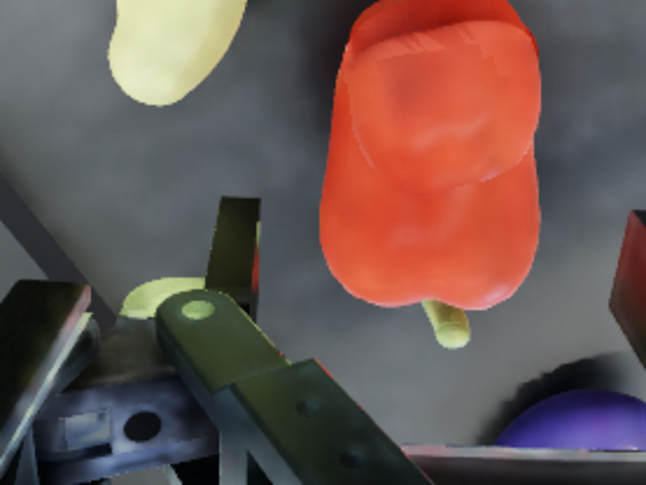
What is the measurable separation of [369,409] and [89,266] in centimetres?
9.0

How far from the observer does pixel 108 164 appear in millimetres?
222

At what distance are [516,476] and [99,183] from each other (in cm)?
15.5

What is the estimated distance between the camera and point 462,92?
161 millimetres

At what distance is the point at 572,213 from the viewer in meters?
0.220

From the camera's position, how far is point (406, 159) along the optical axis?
165mm

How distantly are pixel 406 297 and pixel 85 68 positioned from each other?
0.302 ft

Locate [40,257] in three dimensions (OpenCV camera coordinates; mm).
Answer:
(-72, 4, 227)

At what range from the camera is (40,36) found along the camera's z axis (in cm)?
20.4

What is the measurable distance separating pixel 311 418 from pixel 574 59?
13.2 cm

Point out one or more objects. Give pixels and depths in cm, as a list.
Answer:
- red toy pepper [411,194]: 17.1 cm

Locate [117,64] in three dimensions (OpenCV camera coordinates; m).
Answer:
(-0.037, -0.032, 0.162)

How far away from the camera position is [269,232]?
23.0 cm

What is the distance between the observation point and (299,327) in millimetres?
247

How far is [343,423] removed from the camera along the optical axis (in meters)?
0.094
